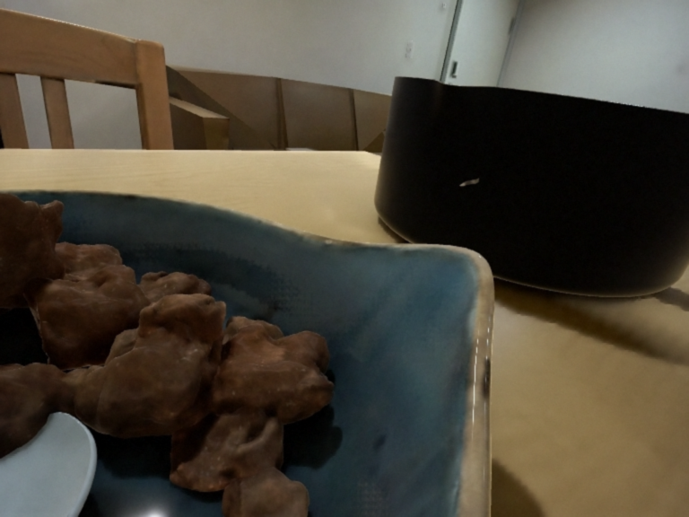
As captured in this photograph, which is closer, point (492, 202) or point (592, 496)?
point (592, 496)

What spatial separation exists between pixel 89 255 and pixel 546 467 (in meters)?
0.149

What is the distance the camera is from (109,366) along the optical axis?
8.1cm

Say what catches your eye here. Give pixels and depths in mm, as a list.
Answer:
- wooden chair (44, 56): 450 mm

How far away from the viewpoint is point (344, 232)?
0.245 m

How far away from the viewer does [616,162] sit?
17.0cm

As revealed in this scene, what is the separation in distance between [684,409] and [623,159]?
3.94 inches

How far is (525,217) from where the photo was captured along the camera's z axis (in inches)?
7.41

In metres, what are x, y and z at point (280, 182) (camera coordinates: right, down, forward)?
(-0.054, -0.063, 0.332)

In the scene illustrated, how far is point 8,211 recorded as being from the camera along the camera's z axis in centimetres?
9.2

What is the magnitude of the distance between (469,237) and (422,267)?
0.108 m

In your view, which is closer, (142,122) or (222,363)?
(222,363)

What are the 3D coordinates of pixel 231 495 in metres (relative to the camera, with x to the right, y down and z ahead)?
(-0.021, 0.044, 0.074)

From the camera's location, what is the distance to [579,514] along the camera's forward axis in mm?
93

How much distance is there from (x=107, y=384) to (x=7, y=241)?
4.5cm

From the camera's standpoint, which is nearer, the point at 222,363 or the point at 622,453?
the point at 222,363

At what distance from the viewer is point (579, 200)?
17.9 cm

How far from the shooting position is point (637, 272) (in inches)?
7.65
